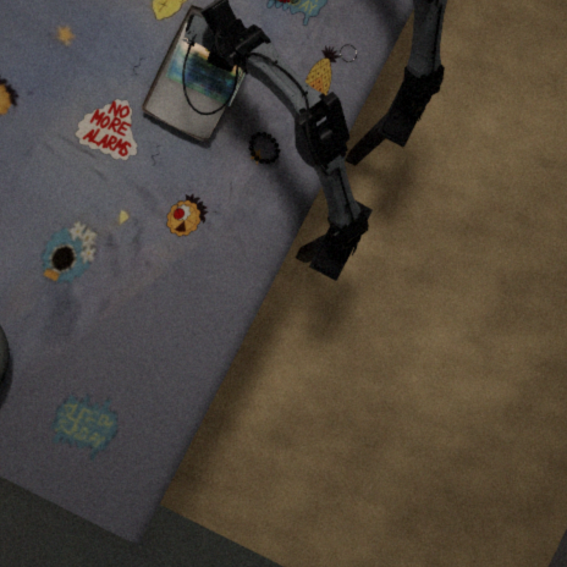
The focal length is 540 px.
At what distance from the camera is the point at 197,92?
4.489ft

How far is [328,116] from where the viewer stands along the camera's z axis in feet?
3.61

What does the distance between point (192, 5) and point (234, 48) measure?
1.176 feet

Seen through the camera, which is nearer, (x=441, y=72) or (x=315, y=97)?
(x=315, y=97)

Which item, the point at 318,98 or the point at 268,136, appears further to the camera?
the point at 268,136

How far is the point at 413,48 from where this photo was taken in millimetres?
1279

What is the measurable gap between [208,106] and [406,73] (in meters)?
0.49

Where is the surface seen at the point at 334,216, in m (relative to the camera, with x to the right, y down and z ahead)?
(0.114, -0.154, 1.260)

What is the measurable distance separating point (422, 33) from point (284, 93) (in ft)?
1.28

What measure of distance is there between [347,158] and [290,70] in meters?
0.91

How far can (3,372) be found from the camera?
3.866ft

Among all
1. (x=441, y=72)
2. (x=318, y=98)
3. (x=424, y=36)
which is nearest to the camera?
(x=318, y=98)

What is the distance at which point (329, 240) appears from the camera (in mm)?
1411

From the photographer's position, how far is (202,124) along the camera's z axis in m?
1.37

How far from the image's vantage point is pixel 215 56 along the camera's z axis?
124.4 cm

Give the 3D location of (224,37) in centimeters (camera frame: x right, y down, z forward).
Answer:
(-12.5, -51.3, 111.4)

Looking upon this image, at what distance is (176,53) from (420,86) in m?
0.60

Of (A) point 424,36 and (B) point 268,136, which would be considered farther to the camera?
(B) point 268,136

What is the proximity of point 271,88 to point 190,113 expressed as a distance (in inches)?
13.98

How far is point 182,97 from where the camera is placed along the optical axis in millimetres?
1362

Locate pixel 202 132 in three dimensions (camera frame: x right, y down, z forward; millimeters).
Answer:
(-210, -389, 1369)

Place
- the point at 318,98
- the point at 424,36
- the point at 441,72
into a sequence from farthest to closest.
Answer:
the point at 441,72
the point at 424,36
the point at 318,98

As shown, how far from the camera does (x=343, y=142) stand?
110.4cm
